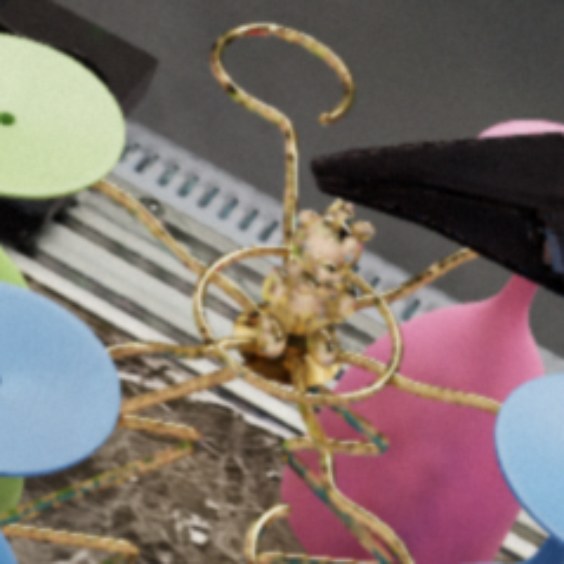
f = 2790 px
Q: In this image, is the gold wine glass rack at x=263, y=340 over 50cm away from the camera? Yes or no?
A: Yes
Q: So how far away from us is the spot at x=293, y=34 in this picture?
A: 94.2cm
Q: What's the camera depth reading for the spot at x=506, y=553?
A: 123.4cm
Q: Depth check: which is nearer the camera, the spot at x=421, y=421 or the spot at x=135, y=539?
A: The spot at x=421, y=421
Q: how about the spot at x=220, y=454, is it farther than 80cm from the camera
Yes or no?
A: Yes
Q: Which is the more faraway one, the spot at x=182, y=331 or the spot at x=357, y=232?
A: The spot at x=182, y=331
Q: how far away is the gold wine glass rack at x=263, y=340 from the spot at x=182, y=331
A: 42.6cm
